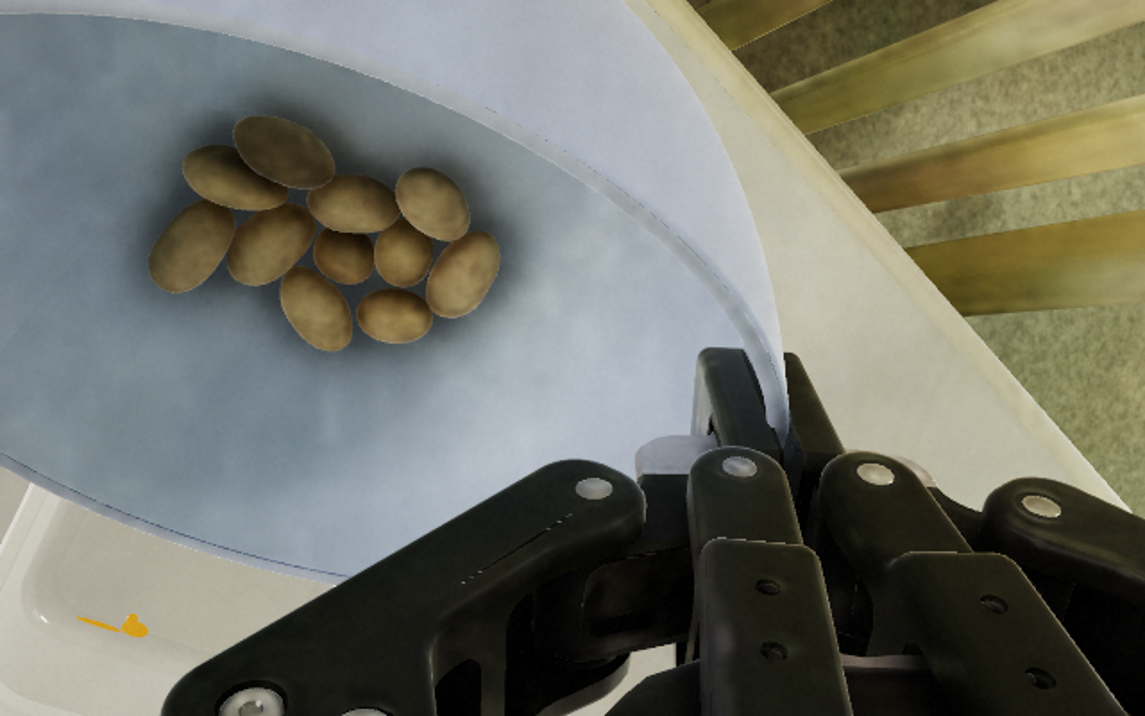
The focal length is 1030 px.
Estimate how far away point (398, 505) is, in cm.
22.6
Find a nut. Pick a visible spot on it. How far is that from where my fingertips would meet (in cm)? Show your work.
Where the fingertips would meet: at (742, 399), depth ≈ 17.1 cm
Nut: at (281, 160), depth ≈ 19.8 cm
Ahead = object depth - fingertip depth = 19.8 - 17.1 = 2.7 cm
Right of the fingertips ≈ -8.4 cm
Down from the fingertips ≈ -4.5 cm
Distance = √(ahead² + right² + down²) = √(2.7² + (-8.4)² + (-4.5)²) = 9.9 cm
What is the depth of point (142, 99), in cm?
19.5
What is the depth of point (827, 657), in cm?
8.8
